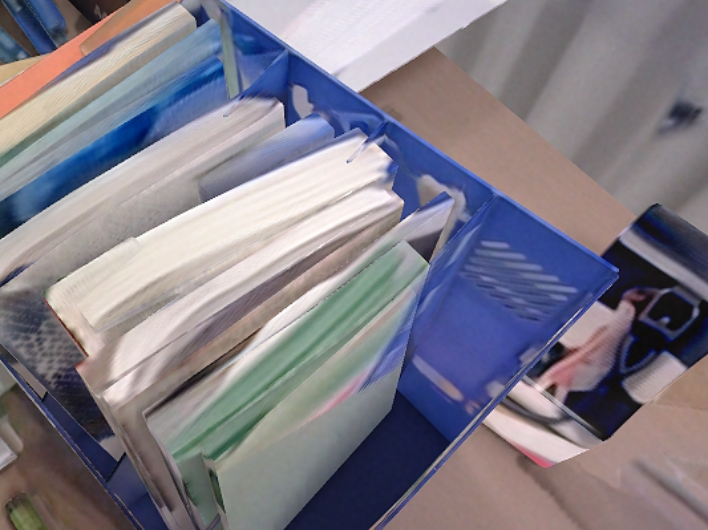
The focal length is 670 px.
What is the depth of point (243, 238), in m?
0.375
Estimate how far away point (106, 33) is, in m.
0.564
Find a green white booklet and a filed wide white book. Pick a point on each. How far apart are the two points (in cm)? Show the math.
Green white booklet: at (172, 427), depth ≈ 31.9 cm
Filed wide white book: at (177, 270), depth ≈ 36.4 cm
Offset across the image ≈ 7.4 cm
Depth offset = 36.4 - 31.9 = 4.5 cm
Straight-line distance = sqrt(offset across the image^2 + depth offset^2) = sqrt(7.4^2 + 4.5^2) = 8.7 cm
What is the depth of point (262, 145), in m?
0.420
